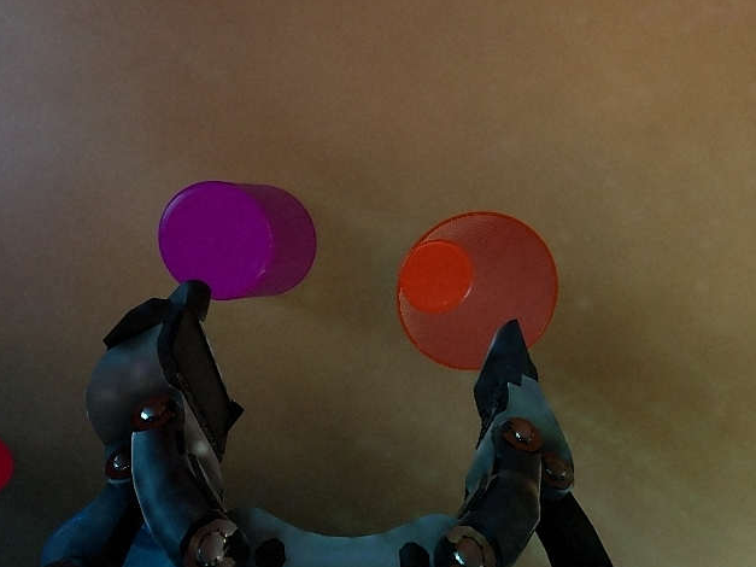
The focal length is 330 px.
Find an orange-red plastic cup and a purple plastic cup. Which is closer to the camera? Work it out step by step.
Orange-red plastic cup: pixel (456, 273), depth: about 23.9 cm
Purple plastic cup: pixel (253, 253), depth: about 15.7 cm
Compare the depths: 15.7 < 23.9
Answer: purple plastic cup
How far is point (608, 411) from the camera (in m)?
0.262
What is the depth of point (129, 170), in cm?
22.9
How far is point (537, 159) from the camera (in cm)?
22.7
